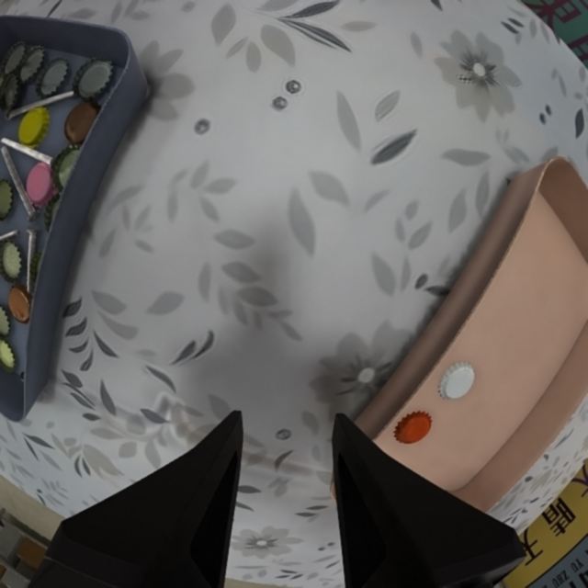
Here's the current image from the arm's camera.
closer one (the pink bottle cap at pixel (44,188), the white bottle cap at pixel (449,385)): the pink bottle cap
range to the pale green bottle cap at pixel (14,265): 15 cm
the screw at pixel (30,210) farther than the spot at pixel (78,163) by: 3 cm
